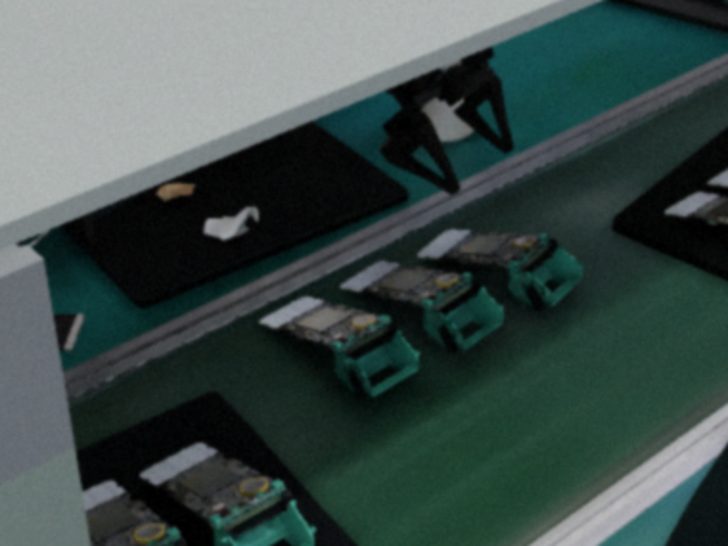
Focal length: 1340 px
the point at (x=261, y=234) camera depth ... 1.5 m
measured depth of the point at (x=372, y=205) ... 1.5 m
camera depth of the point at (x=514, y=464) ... 1.2 m
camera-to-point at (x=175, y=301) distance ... 1.4 m
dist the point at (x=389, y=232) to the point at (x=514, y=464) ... 0.4 m
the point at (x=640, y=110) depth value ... 1.7 m
